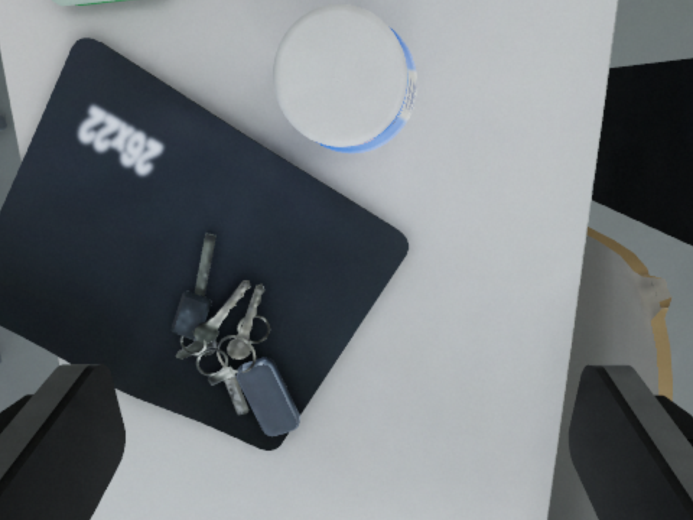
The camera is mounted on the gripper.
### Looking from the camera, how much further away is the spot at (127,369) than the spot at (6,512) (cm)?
34.5 centimeters

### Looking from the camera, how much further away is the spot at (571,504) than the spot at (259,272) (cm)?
9.9 centimeters

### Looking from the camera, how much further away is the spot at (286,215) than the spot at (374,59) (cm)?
22.5 centimeters

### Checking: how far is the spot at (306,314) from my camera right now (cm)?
40.6 centimeters

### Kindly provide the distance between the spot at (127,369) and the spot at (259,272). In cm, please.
12.9 centimeters

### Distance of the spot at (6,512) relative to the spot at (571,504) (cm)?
53.4 centimeters

